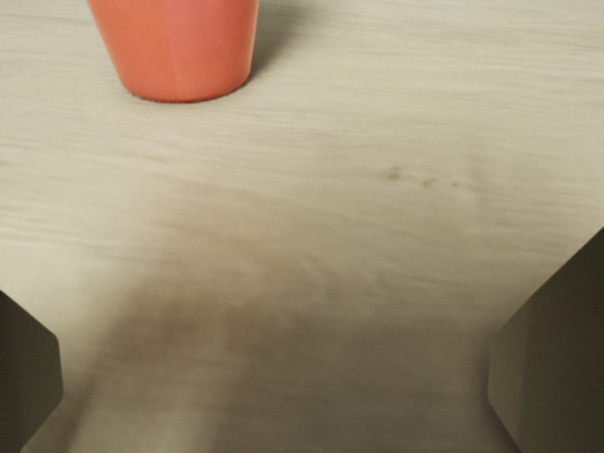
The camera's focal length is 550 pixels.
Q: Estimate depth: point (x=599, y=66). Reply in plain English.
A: Point (x=599, y=66) lies at roughly 0.226 meters from the camera.
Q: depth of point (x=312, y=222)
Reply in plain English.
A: The distance between the lens and point (x=312, y=222) is 0.147 meters.
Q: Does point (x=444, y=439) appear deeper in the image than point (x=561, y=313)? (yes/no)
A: yes
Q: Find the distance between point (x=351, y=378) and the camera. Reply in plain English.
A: Point (x=351, y=378) lies at roughly 0.109 meters from the camera.
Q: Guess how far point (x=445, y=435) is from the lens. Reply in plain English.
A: Point (x=445, y=435) sits 0.100 meters from the camera.
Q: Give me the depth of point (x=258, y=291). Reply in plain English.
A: The depth of point (x=258, y=291) is 0.127 meters.
